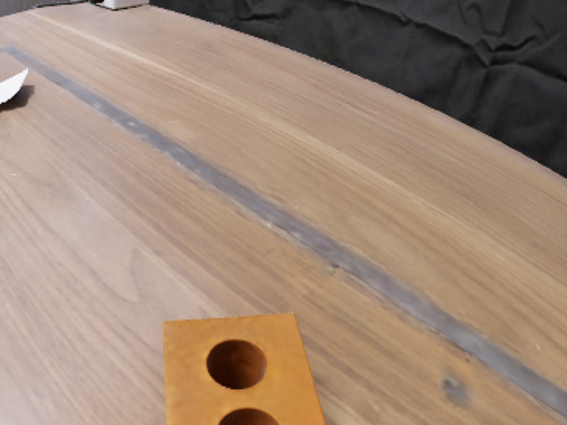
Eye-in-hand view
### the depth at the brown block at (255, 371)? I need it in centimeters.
Somewhere near 16.3 centimeters.

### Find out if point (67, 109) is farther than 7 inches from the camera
yep

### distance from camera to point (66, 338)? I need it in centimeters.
That's 18.6 centimeters.

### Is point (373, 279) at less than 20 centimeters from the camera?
nope

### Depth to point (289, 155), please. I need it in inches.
That's 13.3 inches.

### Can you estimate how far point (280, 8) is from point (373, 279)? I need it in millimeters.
Straight line: 531 millimeters.

